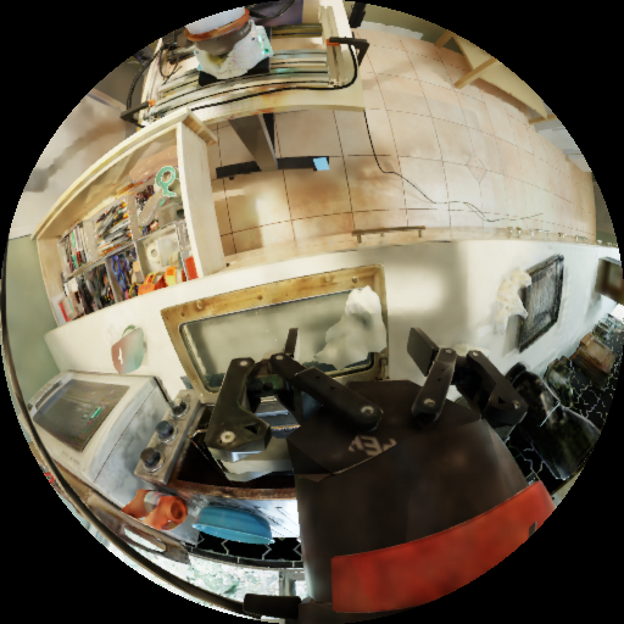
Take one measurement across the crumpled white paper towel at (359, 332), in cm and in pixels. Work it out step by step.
Physical span ≈ 11.5 cm
Endpoints: (337, 370), (378, 301)
Apparent span = √((378 − 337)² + (370 − 301)²) = 80 px
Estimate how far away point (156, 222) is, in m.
0.449
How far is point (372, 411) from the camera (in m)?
0.068
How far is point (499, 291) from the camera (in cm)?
37.0
